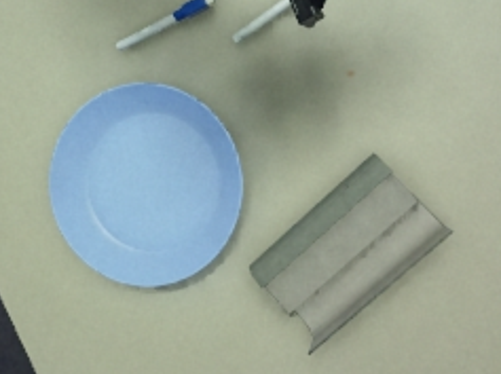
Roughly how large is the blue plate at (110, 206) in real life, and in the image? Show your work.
True size: about 18.8 cm
Edge pixels: (75, 114), (216, 255)
Size in pixels = sqrt((216 - 75)^2 + (255 - 114)^2) = 199 px
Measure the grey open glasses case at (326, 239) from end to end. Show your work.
True size: about 15.0 cm
Edge pixels: (267, 293), (397, 176)
Size in pixels = sqrt((397 - 267)^2 + (293 - 176)^2) = 175 px
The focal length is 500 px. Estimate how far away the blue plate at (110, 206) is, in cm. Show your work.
Depth = focal length * true size / size in pixels = 500 * 18.8 / 199 = 47.2 cm
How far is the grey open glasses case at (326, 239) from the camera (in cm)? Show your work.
Depth = focal length * true size / size in pixels = 500 * 15.0 / 175 = 42.9 cm
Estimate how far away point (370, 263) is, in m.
0.45
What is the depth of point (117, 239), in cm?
49.1
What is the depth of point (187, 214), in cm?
47.7
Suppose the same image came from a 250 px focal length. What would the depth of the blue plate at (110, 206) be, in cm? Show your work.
Depth = focal length * true size / size in pixels = 250 * 18.8 / 199 = 23.6 cm
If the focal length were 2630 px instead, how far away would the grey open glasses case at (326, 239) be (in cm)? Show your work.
Depth = focal length * true size / size in pixels = 2630 * 15.0 / 175 = 225.4 cm
